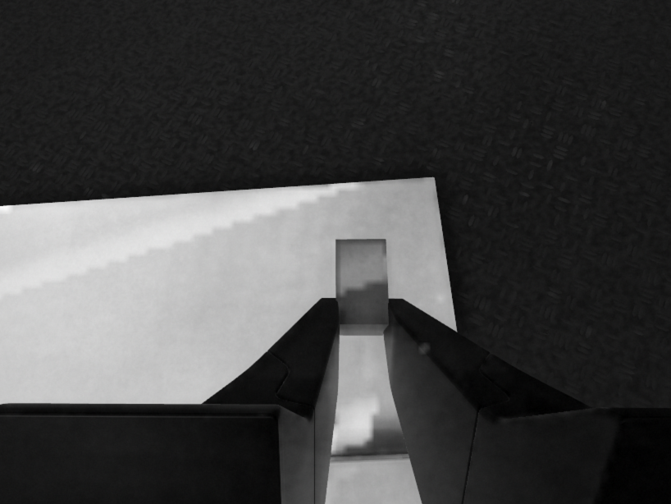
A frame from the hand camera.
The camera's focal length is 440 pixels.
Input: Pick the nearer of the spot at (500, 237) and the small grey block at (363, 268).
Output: small grey block at (363, 268)
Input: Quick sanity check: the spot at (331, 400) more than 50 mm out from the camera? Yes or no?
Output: Yes
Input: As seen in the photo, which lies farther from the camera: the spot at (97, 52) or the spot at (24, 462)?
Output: spot at (97, 52)
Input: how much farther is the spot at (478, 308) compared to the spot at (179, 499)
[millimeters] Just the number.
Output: 149
